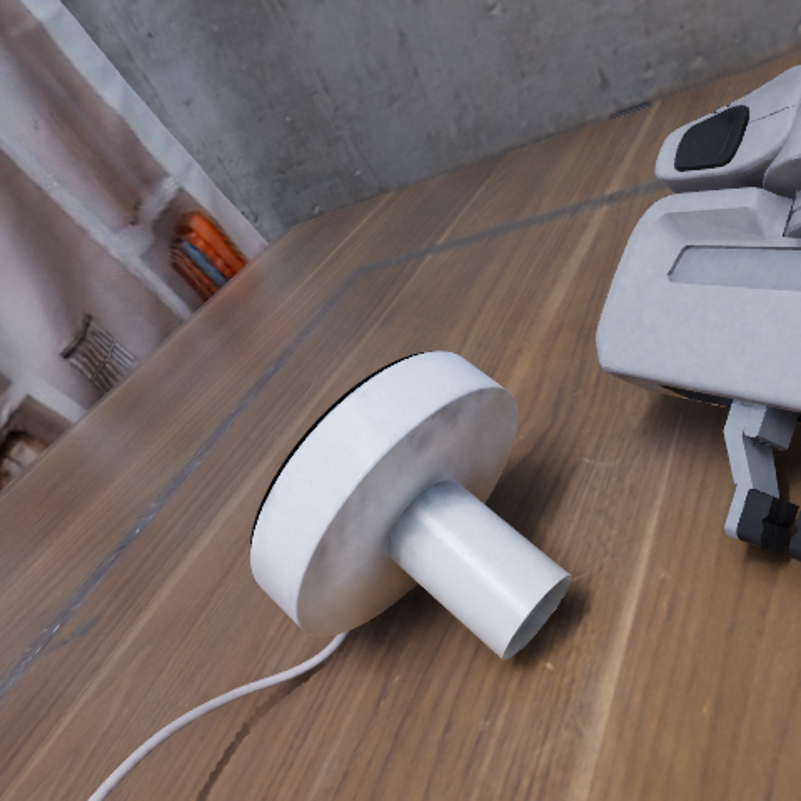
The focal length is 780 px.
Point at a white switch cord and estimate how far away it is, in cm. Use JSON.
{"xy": [339, 639], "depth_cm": 33.9}
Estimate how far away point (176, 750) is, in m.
0.335
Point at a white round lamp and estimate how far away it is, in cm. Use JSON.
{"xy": [392, 518], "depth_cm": 28.7}
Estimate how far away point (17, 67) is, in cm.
79.9
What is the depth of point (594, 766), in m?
0.246
